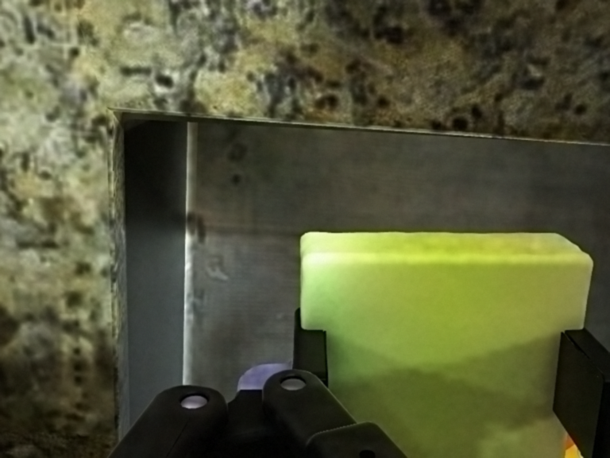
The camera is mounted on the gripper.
Along the viewing direction, how far away is the spot at [496, 280]? -> 14.3 centimeters
From the camera, how far is the spot at [102, 430]? -> 24.6 centimeters
For the spot at [247, 243] and the spot at [173, 68], how much farther from the camera is the first? -> 18.2 centimeters
Work out how far the spot at [86, 263] is from the camera's viewpoint. -> 22.5 centimeters
how far apart the spot at [496, 280] and the spot at [41, 273] -> 16.3 centimeters
Which has more distance from the camera: the spot at [41, 273] or the spot at [453, 308]? -> the spot at [41, 273]
Between the spot at [173, 68] and the spot at [247, 243], what's the distance? -> 19.2 centimeters
Estimate the real-world distance between the spot at [453, 308] and the spot at [86, 263]. -> 14.0 centimeters
